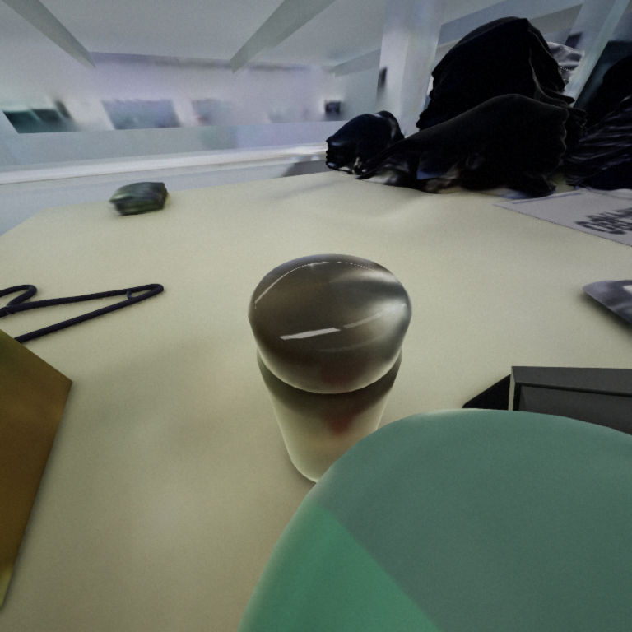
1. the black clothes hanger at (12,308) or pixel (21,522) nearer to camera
pixel (21,522)
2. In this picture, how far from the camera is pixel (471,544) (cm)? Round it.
2
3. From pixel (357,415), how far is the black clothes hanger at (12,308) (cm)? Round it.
54
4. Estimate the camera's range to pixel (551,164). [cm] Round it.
72
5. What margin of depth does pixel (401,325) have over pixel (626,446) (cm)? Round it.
5
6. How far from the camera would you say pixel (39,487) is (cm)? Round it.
17
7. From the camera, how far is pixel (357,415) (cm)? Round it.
9
